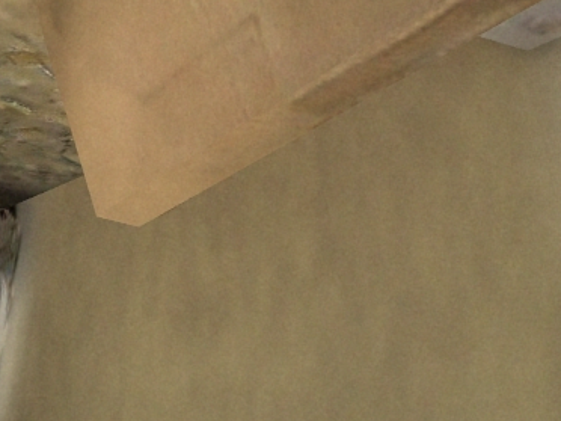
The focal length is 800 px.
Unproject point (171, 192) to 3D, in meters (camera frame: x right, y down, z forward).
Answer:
(-0.046, -0.008, 0.336)

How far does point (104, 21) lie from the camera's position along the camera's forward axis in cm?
35.0

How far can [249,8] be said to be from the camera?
27.7 cm

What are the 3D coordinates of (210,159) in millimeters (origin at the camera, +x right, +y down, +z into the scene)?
(-27, -20, 307)

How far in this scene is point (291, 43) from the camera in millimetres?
261

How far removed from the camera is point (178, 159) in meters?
0.311

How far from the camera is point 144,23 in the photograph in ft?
1.072

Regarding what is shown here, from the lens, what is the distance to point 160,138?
1.049 ft

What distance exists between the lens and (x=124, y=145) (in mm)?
340

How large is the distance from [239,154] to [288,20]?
2.43 inches

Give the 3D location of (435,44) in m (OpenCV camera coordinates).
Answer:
(0.046, -0.049, 0.238)

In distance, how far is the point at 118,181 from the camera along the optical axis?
13.57 inches

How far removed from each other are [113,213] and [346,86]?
143 millimetres

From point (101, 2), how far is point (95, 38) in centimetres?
1.7

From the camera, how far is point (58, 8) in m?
0.384
